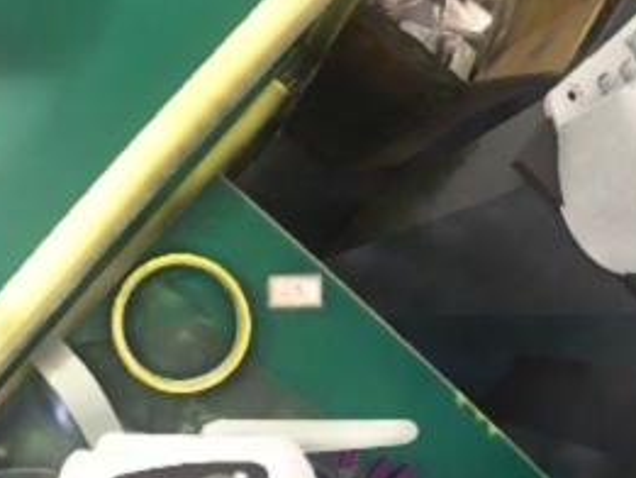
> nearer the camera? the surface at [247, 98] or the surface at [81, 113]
surface at [81, 113]
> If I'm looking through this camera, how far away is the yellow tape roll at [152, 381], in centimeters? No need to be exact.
42
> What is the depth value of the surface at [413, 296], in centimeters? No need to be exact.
96
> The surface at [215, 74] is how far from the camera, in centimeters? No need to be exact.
40
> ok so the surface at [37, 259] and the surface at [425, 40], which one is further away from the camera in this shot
surface at [425, 40]
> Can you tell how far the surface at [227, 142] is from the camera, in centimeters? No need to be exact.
77
